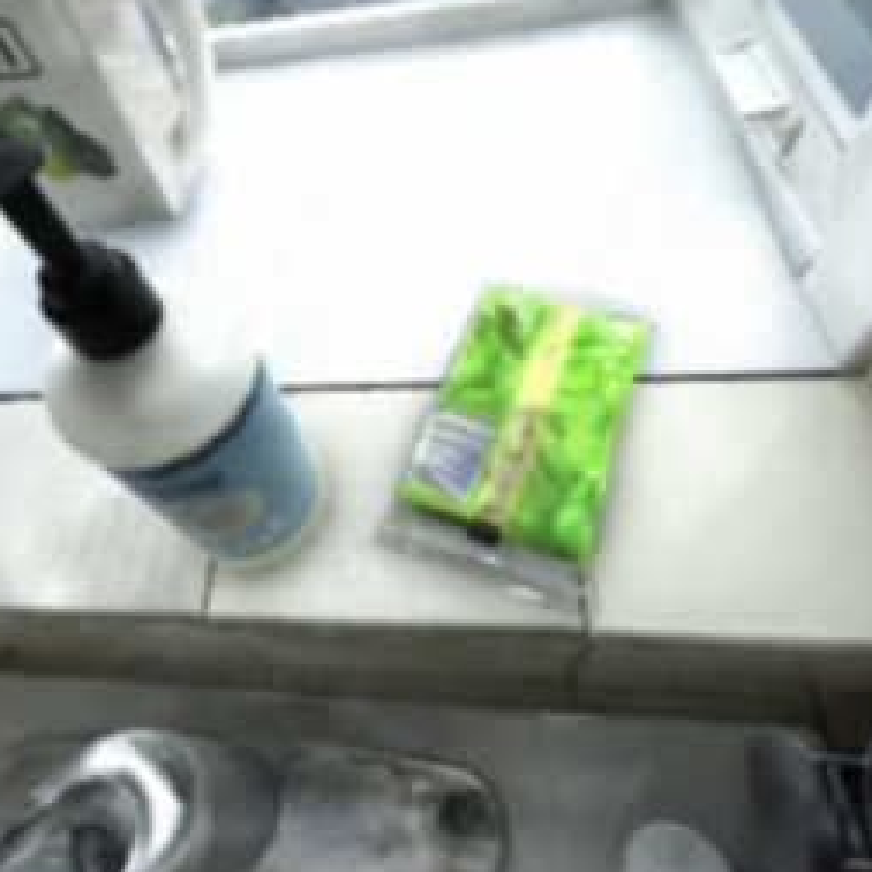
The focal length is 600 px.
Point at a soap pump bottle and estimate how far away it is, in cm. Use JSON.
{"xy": [192, 378], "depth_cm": 16.4}
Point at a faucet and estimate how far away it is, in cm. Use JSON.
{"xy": [382, 828], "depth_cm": 25.9}
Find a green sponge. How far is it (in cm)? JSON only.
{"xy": [520, 358], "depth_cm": 27.2}
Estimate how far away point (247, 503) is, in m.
0.208
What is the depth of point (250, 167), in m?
0.412
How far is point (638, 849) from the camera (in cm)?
24.9
